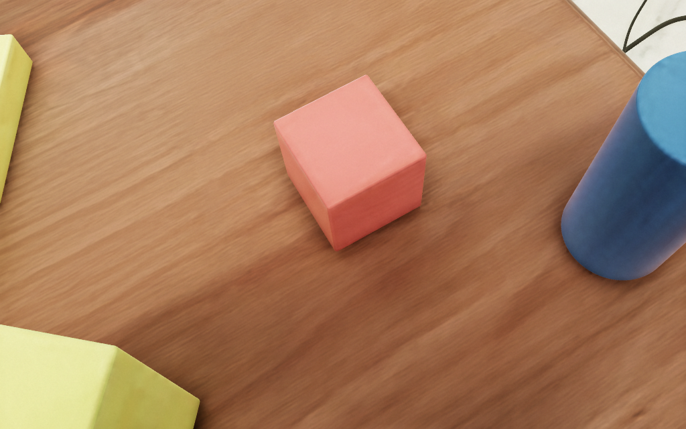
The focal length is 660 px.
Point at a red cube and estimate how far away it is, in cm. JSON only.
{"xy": [360, 186], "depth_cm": 16.2}
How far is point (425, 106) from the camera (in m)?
0.206
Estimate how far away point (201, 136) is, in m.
0.206
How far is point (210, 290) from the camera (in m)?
0.184
